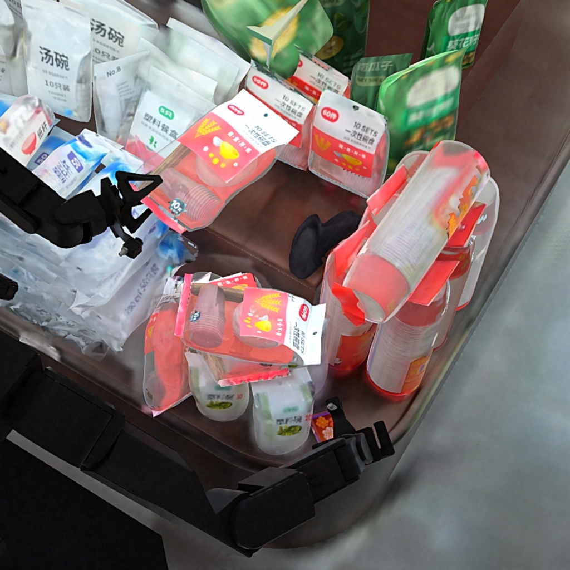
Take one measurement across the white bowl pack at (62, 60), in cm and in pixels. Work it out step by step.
True span ≈ 13.5 cm
Edges: (25, 62), (92, 59)
Span in the image = √((92 − 25)² + (62 − 59)²) = 67 px
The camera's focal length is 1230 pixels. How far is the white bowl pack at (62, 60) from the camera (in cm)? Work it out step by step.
Depth = focal length × true span / span in the image = 1230 × 13.5 / 67 = 247.8 cm
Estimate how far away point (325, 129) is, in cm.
234.8
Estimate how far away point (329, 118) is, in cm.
233.7
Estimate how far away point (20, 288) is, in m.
2.475
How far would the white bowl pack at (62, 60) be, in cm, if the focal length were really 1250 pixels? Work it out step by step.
Depth = focal length × true span / span in the image = 1250 × 13.5 / 67 = 251.9 cm
